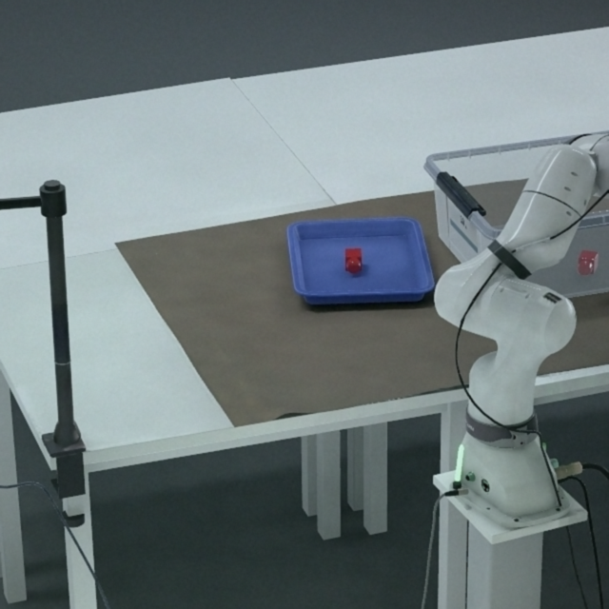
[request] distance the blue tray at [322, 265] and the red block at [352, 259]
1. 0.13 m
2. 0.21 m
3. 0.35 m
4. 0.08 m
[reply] 4
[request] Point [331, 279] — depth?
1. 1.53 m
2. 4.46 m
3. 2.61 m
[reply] 2
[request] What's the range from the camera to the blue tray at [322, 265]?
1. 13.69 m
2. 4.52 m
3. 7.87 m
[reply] 2
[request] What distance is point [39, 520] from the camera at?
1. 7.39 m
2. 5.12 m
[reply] 2
